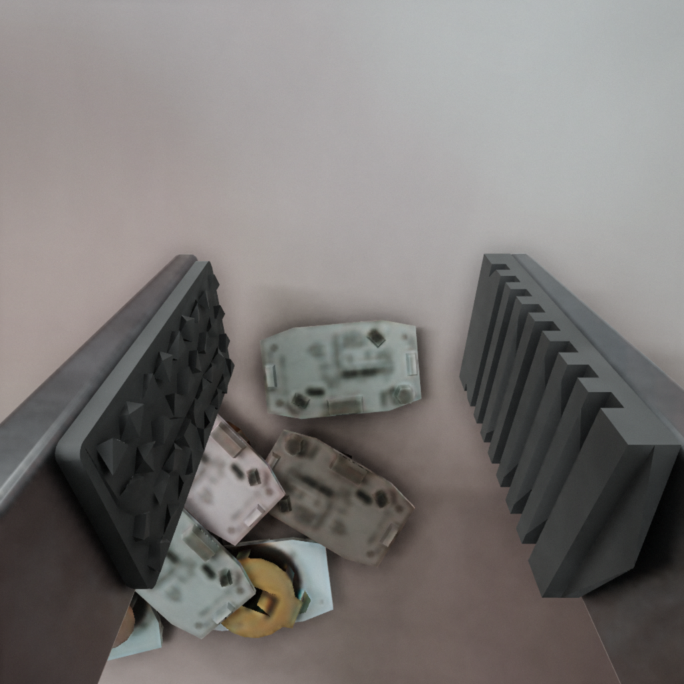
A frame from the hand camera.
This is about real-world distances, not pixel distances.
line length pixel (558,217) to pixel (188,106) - 7.8 centimeters
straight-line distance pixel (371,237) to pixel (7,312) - 7.7 centimeters
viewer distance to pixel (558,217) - 8.4 centimeters
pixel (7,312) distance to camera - 8.4 centimeters
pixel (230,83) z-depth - 8.2 centimeters
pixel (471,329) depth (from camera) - 6.8 centimeters
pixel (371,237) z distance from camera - 8.4 centimeters
